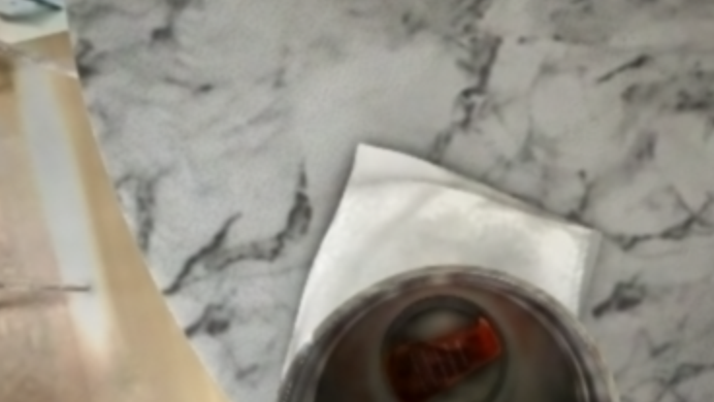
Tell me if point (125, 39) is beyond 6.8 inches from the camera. yes
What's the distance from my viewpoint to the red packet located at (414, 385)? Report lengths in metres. 0.230 metres from the camera.
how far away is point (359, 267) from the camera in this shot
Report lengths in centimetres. 25.1 centimetres or so.
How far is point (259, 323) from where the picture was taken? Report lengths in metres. Close to 0.264 metres.
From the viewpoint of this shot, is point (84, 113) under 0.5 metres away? no
